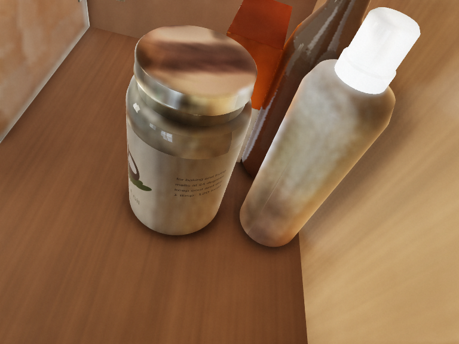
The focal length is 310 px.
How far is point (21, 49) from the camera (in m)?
0.288
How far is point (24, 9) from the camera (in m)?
0.281
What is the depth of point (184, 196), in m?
0.215
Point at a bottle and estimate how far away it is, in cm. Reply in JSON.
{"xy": [334, 108], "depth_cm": 16.2}
